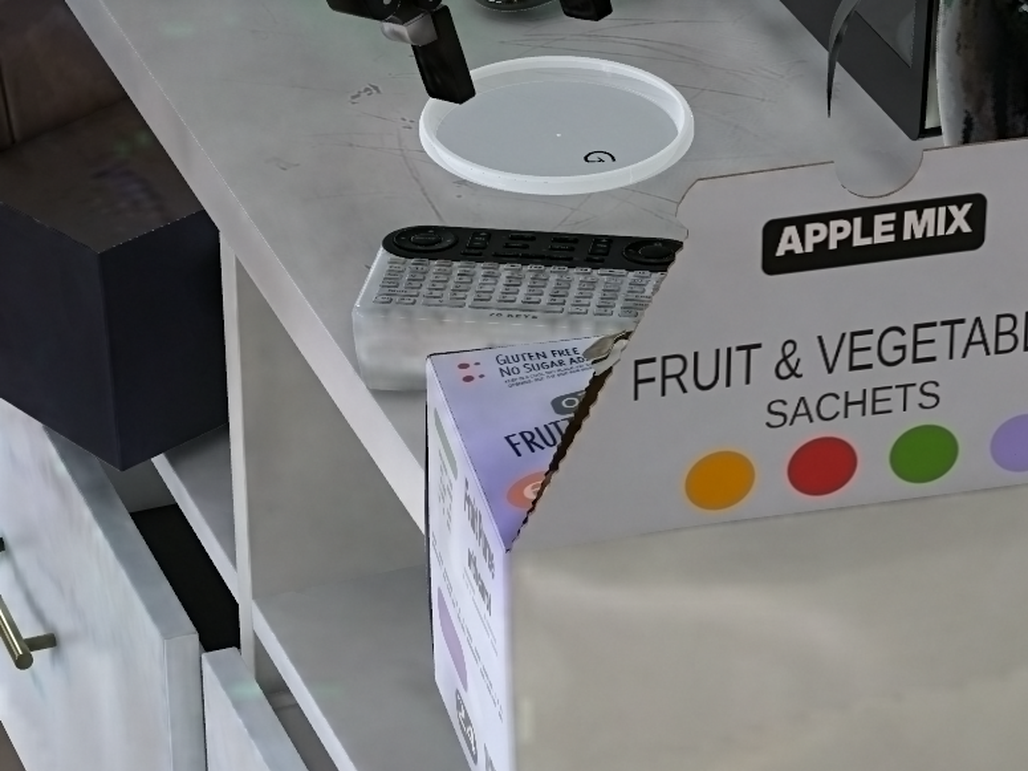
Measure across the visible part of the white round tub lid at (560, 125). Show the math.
Actual size ≈ 11.8 cm
Opposite edges: (419, 125), (693, 125)
Size in the image = 693 - 419 = 274 px
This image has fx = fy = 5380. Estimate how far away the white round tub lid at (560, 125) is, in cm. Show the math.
Depth = focal length × actual size / size in the image = 5380 × 11.8 / 274 = 231.7 cm
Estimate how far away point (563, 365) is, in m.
1.884
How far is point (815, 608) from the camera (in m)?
1.821
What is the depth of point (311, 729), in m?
2.424
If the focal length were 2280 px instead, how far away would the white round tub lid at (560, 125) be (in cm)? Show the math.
Depth = focal length × actual size / size in the image = 2280 × 11.8 / 274 = 98.2 cm
